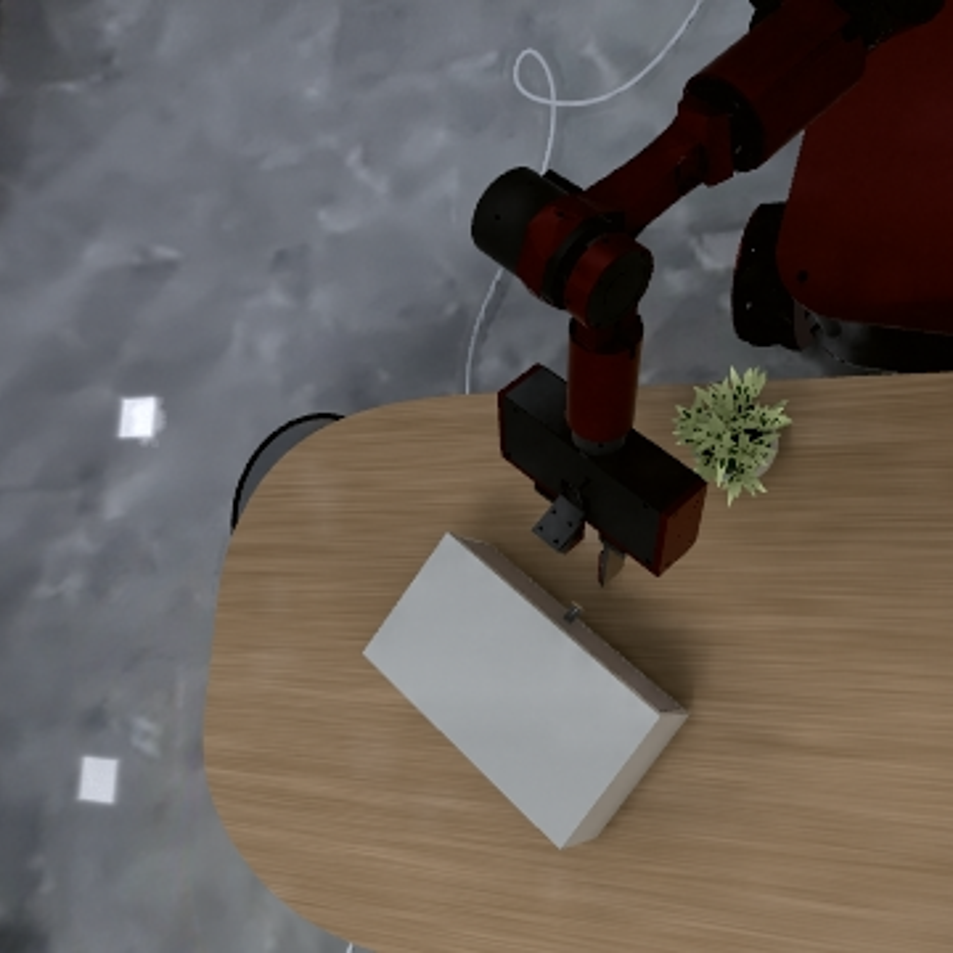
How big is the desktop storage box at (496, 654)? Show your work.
Physical span ≈ 25.7 cm
Endpoints: (416, 574), (632, 789)
Apparent span = √((632 - 416)² + (789 - 574)²) = 305 px
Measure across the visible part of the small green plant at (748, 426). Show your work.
Physical span ≈ 8.6 cm
Endpoints: (696, 460), (785, 403)
Apparent span = √((785 - 696)² + (460 - 403)²) = 106 px
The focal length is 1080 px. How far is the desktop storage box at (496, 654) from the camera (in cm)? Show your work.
Depth = focal length · physical span / apparent span = 1080 · 25.7 / 305 = 91.0 cm
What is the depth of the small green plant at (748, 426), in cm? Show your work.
Depth = focal length · physical span / apparent span = 1080 · 8.6 / 106 = 87.6 cm
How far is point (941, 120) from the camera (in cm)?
103.1
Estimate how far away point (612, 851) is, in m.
0.913
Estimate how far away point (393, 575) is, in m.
1.057
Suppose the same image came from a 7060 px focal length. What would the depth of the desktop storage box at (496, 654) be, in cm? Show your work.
Depth = focal length · physical span / apparent span = 7060 · 25.7 / 305 = 594.9 cm
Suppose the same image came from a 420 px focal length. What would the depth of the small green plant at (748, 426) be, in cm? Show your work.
Depth = focal length · physical span / apparent span = 420 · 8.6 / 106 = 34.1 cm
